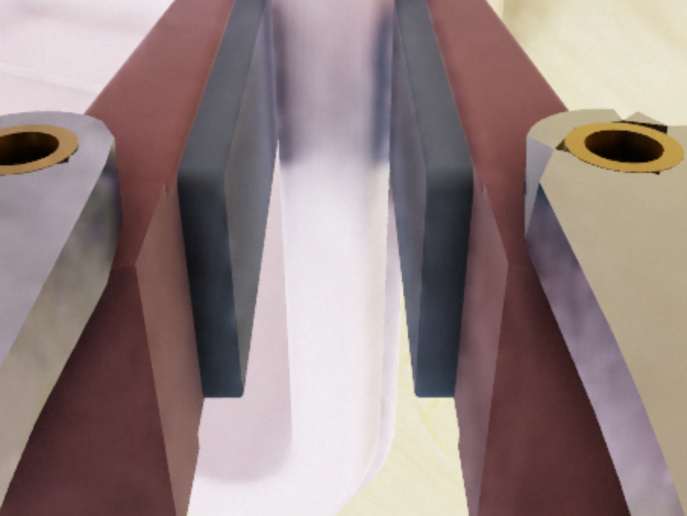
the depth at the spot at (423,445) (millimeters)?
374
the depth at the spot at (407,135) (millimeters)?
72
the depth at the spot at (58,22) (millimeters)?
277
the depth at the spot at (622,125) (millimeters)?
47
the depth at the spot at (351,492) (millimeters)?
125
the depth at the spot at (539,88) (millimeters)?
65
